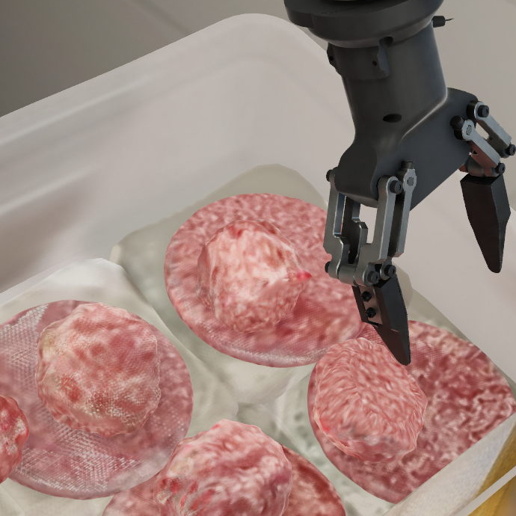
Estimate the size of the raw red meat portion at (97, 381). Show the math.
Actual size ≈ 8.0 cm
Edge pixels: (97, 303), (97, 433)
Apparent size = 433 - 303 = 130 px
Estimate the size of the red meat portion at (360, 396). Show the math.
Actual size ≈ 8.0 cm
Edge pixels: (323, 356), (411, 451)
Apparent size = √((411 - 323)² + (451 - 356)²) = 129 px
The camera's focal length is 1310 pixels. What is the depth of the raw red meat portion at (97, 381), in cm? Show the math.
Distance = focal length · actual size / apparent size = 1310 · 8.0 / 130 = 80.6 cm
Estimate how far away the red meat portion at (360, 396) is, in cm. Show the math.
Distance = focal length · actual size / apparent size = 1310 · 8.0 / 129 = 81.2 cm
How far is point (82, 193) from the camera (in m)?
0.92
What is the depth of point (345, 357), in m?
0.81
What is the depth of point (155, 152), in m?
0.95
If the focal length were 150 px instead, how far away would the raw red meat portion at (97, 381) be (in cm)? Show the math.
Distance = focal length · actual size / apparent size = 150 · 8.0 / 130 = 9.2 cm
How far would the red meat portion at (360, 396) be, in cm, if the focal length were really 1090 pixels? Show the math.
Distance = focal length · actual size / apparent size = 1090 · 8.0 / 129 = 67.6 cm
